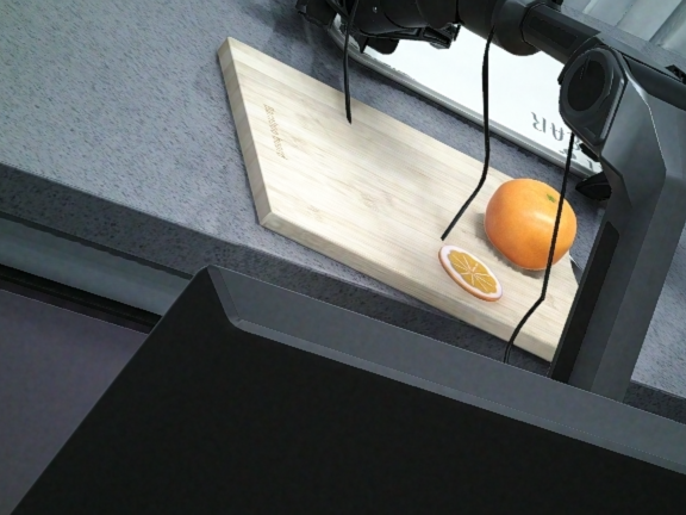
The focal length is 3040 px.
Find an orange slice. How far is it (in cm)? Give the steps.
Location: (462, 266)
Opposite edges: (443, 246), (497, 300)
Size in the image = sqrt((497 - 443)^2 + (300 - 246)^2) = 76 px
True size ≈ 5.9 cm
Distance = focal length * true size / size in the image = 3040 * 5.9 / 76 = 236.0 cm
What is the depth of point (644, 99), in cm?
207.7
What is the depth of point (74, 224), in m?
2.075
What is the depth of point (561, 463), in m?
1.093
